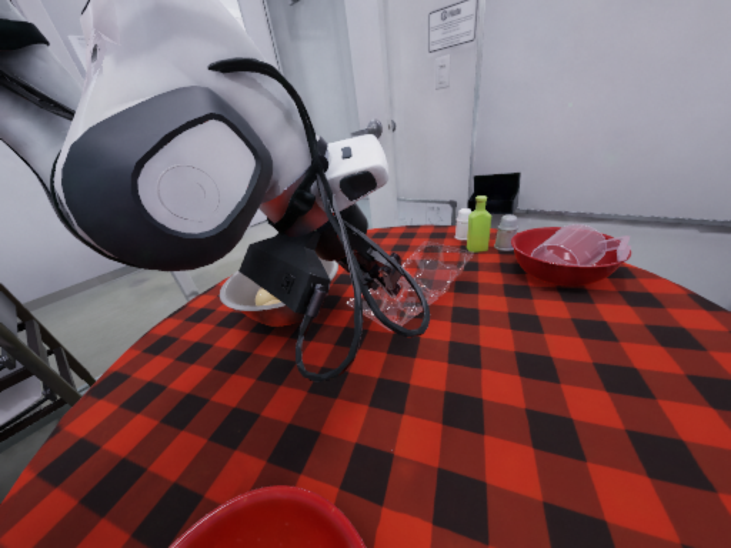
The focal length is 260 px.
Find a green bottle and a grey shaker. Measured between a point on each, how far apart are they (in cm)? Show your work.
Green bottle: at (473, 244), depth ≈ 56.6 cm
Grey shaker: at (501, 243), depth ≈ 56.0 cm
Offset in the image plane ≈ 6.0 cm
Depth offset = 56.6 − 56.0 = 0.6 cm
Distance = √(offset in the image plane² + depth offset²) = √(6.0² + 0.6²) = 6.0 cm
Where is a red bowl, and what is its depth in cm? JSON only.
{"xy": [533, 239], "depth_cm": 51.1}
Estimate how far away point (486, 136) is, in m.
1.19
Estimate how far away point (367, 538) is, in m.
0.20
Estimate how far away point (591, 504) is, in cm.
19.9
